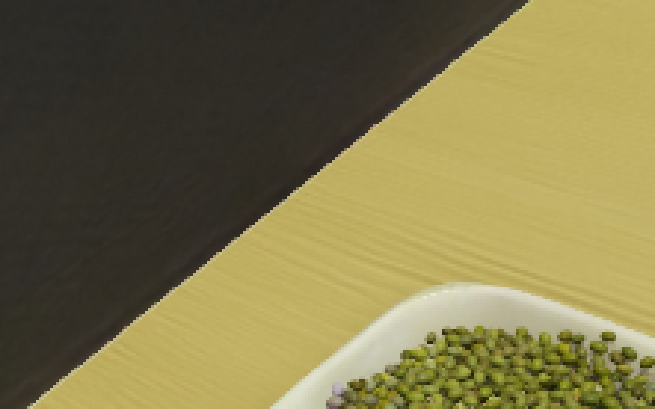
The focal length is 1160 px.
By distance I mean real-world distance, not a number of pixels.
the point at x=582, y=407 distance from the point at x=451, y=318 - 5.4 cm
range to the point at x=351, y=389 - 33.6 cm
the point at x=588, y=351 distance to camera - 34.7 cm
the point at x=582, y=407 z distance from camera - 32.9 cm
